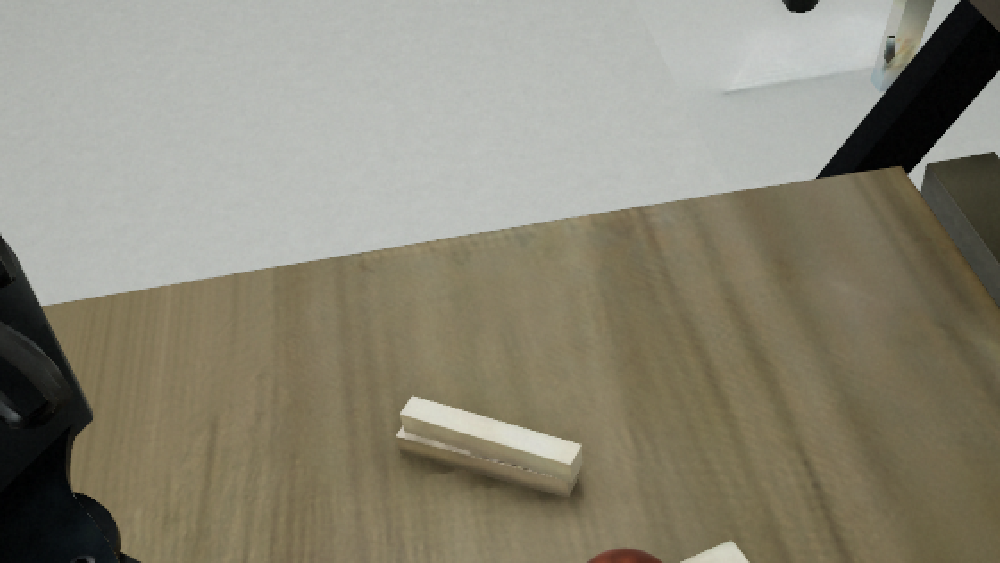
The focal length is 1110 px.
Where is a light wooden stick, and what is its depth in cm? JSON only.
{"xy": [413, 447], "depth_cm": 42.0}
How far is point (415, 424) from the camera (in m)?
0.413
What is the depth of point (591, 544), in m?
0.388
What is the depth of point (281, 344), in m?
0.478
